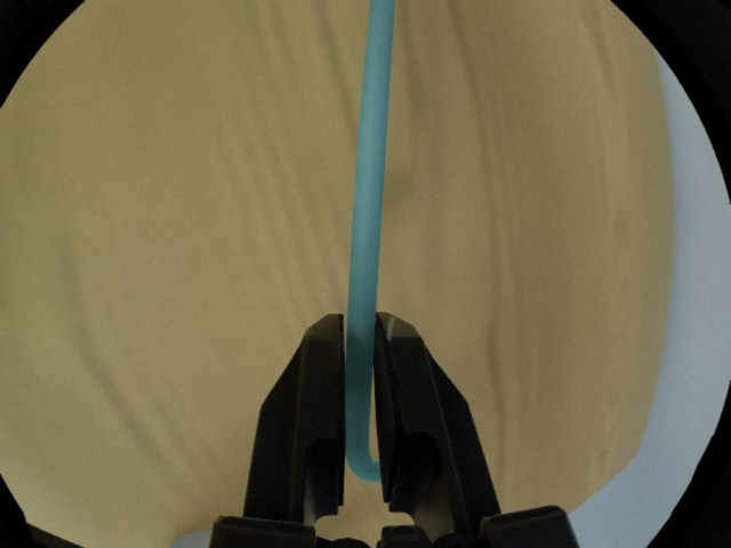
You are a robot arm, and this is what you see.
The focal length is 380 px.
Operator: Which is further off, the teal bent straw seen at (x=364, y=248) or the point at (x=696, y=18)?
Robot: The teal bent straw seen at (x=364, y=248)
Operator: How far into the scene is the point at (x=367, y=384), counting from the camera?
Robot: Approximately 0.096 metres
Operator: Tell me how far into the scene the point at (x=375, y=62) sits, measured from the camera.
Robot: Approximately 0.088 metres
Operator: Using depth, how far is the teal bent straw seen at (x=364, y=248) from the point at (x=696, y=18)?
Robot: Approximately 0.084 metres
